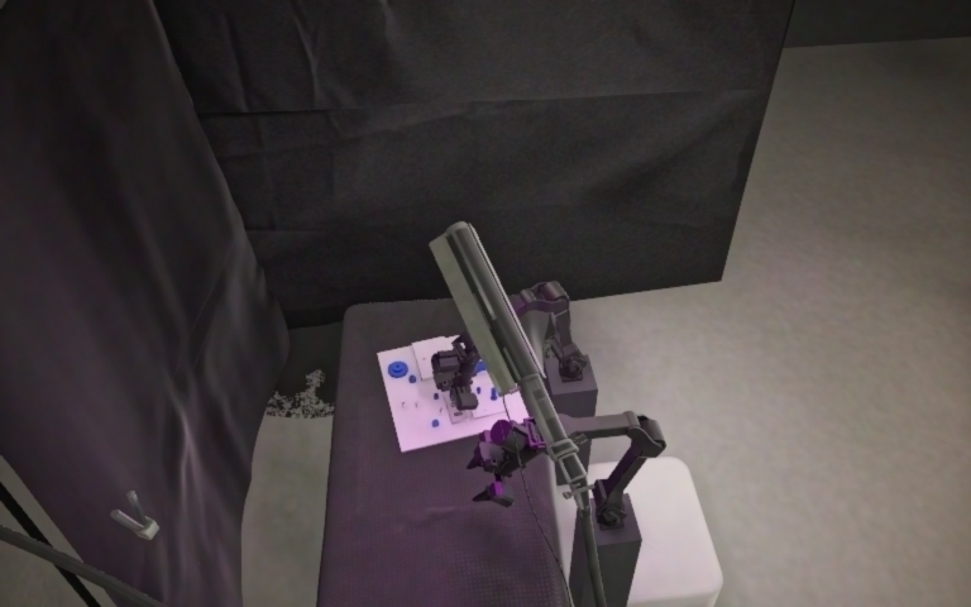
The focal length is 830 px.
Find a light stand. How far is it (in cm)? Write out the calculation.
Pixel: (492, 321)
Edge pixels: (452, 223), (592, 525)
Size in the image = √((592 − 452)² + (525 − 223)²) = 333 px
Real size ≈ 65.7 cm
Depth = focal length × real size / size in the image = 830 × 65.7 / 333 = 163.8 cm
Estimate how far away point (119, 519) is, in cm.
104.1
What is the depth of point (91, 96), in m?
2.053
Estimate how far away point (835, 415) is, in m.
3.313
